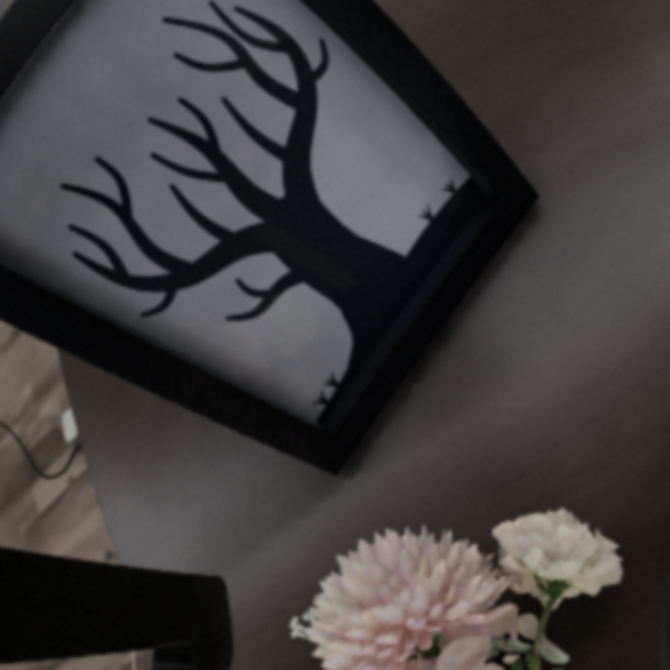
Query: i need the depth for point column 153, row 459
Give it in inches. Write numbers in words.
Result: twelve inches
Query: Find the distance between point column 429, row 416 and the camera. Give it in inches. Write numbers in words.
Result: ten inches
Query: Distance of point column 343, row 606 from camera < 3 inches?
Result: nope
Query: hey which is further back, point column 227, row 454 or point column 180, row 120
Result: point column 227, row 454
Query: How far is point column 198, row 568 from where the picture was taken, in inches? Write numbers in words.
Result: eleven inches
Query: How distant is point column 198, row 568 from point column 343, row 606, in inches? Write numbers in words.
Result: six inches
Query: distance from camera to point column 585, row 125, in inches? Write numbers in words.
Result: ten inches
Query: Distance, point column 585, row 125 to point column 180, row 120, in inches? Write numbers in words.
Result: seven inches
